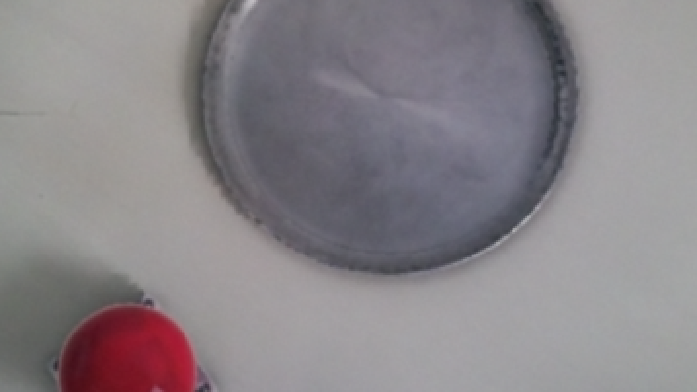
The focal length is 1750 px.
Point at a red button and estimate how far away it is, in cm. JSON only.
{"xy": [116, 355], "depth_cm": 111.0}
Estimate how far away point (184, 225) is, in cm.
121.0
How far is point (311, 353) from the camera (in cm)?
118.0
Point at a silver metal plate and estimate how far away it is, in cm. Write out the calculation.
Position in the image: (373, 86)
Endpoints: (203, 94), (579, 94)
Apparent span = 579 − 203 = 376 px
Physical span ≈ 26.2 cm
Depth = focal length × physical span / apparent span = 1750 × 26.2 / 376 = 121.9 cm
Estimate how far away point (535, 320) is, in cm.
117.6
